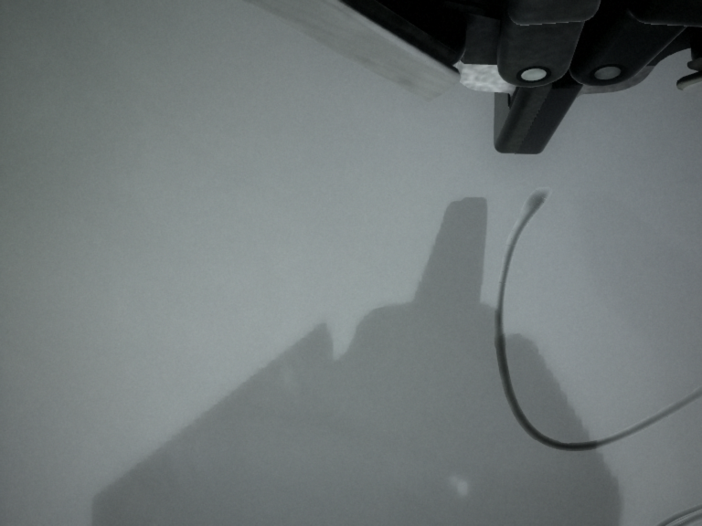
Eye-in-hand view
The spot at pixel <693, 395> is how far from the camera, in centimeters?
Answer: Somewhere near 19.3 centimeters.
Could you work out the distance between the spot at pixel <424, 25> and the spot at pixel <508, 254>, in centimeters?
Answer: My estimate is 9.7 centimeters.
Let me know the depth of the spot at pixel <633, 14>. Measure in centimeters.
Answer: Roughly 9.9 centimeters from the viewpoint.
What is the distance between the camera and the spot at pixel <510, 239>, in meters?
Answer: It's 0.194 meters away.
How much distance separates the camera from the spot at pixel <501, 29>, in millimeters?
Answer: 113 millimeters.
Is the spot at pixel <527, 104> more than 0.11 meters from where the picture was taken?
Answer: yes
